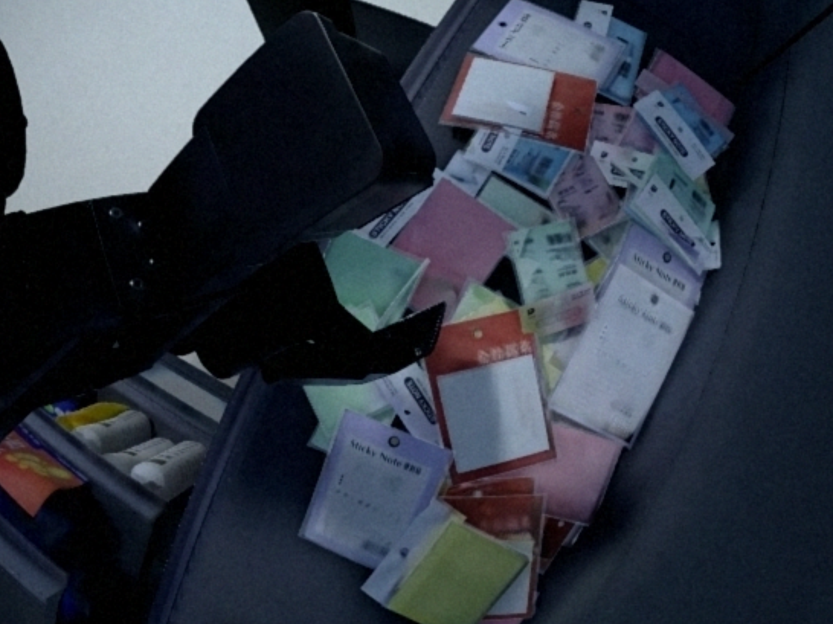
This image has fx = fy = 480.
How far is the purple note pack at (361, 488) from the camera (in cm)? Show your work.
True size: about 8.8 cm
Edges: (320, 471), (420, 513)
Size in the image = sqrt((420 - 320)^2 + (513 - 471)^2) = 108 px
Depth = focal length * true size / size in the image = 480 * 8.8 / 108 = 39.1 cm
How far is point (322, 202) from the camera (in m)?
0.09
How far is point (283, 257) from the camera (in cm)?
19.0
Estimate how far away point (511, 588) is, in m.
0.36
